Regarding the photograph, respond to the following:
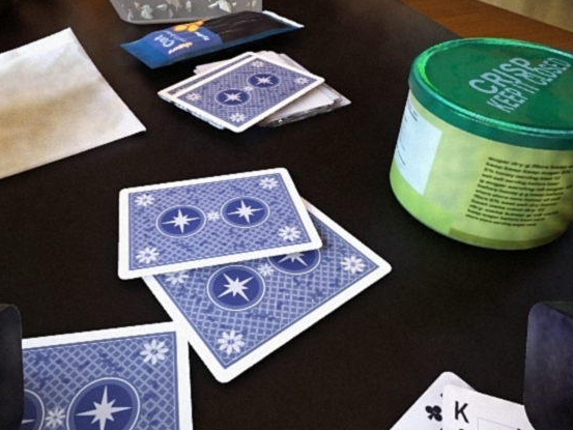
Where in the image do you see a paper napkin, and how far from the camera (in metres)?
(61,98), 0.295 metres

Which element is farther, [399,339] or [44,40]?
[44,40]

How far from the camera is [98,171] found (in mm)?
249

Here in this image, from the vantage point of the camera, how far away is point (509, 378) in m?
0.177

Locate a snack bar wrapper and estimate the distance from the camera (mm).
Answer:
(159, 49), 337 mm

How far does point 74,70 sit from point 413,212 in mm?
245

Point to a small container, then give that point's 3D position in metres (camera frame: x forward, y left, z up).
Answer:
[437,159], at (0.207, -0.063, 0.024)

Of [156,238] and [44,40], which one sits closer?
[156,238]

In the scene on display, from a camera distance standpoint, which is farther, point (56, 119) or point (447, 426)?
point (56, 119)

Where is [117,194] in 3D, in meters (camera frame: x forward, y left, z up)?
(0.236, 0.088, 0.011)

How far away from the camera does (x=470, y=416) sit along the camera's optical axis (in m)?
0.163

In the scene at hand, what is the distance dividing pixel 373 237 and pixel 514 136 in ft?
0.237

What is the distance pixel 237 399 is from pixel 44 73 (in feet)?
0.880

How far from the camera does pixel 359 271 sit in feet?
0.676

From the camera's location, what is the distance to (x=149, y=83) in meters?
0.326

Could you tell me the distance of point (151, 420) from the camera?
154 mm

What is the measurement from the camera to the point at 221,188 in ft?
0.792

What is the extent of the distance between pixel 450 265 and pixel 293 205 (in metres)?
0.074

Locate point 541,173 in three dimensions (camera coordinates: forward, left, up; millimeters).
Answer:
(191, -96, 16)

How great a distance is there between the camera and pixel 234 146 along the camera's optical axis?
10.73 inches
